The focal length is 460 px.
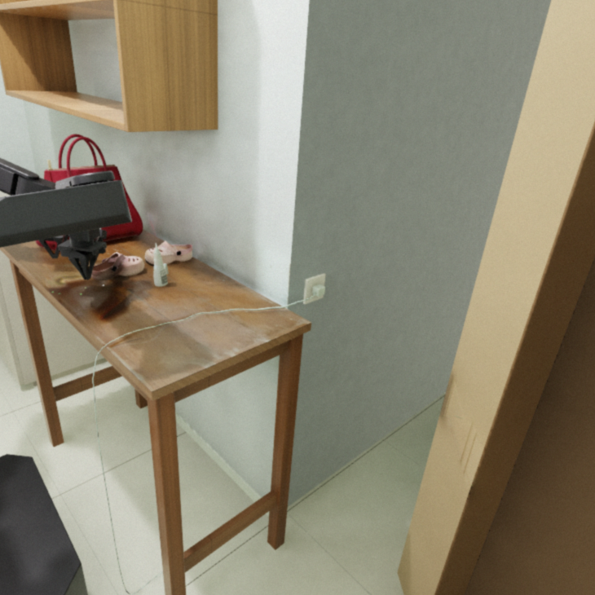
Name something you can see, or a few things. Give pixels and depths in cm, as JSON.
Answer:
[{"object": "red handbag", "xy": [59, 172], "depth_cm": 147.5}, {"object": "pink foam clog", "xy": [121, 261], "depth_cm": 137.0}]

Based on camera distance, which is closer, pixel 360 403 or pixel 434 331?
pixel 360 403

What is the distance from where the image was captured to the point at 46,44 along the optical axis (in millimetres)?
1853

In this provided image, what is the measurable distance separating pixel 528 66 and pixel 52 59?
6.144 ft

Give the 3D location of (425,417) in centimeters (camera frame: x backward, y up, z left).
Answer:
(-227.5, -59.2, -62.7)

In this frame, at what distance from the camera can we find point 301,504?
176.1 cm

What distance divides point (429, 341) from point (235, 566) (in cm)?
119.8

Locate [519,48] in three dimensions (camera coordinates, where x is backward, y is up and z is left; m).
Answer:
(-1.679, 0.892, -0.796)

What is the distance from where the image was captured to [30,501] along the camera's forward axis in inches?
55.39

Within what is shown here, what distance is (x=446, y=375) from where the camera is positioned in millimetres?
2393

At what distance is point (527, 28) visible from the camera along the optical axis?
1665 mm

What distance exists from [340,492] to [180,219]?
121.2cm

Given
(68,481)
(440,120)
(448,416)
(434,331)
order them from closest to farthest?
(448,416)
(440,120)
(68,481)
(434,331)

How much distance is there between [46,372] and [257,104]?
131.1 centimetres

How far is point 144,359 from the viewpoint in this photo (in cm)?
101.2

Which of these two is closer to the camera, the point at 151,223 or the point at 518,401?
the point at 518,401

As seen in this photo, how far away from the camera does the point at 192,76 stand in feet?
4.027

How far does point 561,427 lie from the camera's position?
0.828 metres
